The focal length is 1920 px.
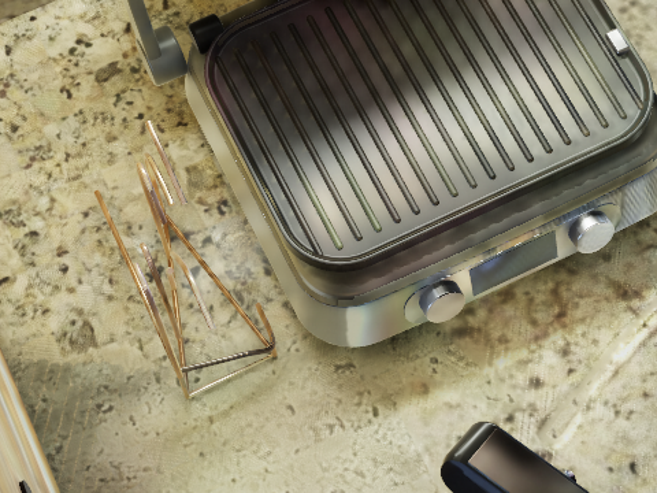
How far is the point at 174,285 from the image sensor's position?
1323 mm

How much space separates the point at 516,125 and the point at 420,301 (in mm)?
143

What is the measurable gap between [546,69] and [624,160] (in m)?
0.09

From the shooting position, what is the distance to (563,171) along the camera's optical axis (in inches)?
52.82

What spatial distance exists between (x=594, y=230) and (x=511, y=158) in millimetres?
78

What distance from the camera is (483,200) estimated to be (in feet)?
4.38

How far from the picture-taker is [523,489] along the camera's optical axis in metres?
0.92

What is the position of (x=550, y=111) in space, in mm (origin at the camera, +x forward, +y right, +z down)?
(1362, 157, -95)

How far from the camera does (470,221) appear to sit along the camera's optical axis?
52.77 inches

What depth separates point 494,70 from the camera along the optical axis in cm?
137.9

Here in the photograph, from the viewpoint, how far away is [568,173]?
4.424ft

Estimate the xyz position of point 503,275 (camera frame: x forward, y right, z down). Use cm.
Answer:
(137.0, 12.4, 2.1)

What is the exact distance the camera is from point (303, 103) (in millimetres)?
1377

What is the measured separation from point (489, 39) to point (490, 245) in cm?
15.7
